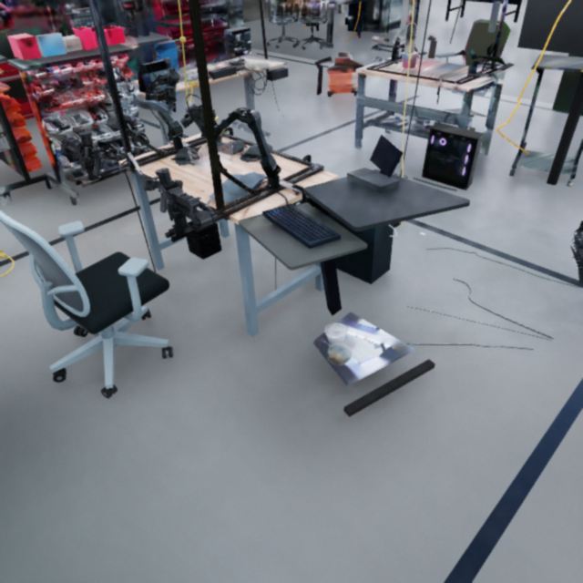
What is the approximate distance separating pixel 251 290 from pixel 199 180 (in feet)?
2.329

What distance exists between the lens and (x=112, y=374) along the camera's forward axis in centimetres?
256.3

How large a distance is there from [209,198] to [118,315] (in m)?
0.781

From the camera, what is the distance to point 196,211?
2111 mm

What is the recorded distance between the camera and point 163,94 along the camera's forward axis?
9.234 ft

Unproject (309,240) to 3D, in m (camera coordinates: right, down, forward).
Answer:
(0.076, -0.217, 2.050)

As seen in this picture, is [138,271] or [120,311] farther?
[120,311]

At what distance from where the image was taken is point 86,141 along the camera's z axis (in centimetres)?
259.8

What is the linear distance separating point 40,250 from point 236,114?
114.7 cm

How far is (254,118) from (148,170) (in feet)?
2.835

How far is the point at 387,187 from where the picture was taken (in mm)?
2268

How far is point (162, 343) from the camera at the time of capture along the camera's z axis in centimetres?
274.8

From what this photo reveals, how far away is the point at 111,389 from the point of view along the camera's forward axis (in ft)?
8.343

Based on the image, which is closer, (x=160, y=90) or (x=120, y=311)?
(x=120, y=311)

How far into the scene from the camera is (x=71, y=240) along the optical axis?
261.6 centimetres

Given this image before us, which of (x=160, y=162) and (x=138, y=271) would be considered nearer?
(x=138, y=271)

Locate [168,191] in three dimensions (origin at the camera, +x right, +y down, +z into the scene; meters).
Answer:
(-0.559, -0.455, 2.175)

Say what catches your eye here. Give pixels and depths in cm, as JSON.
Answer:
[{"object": "keyboard", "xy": [287, 218], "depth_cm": 221.6}]
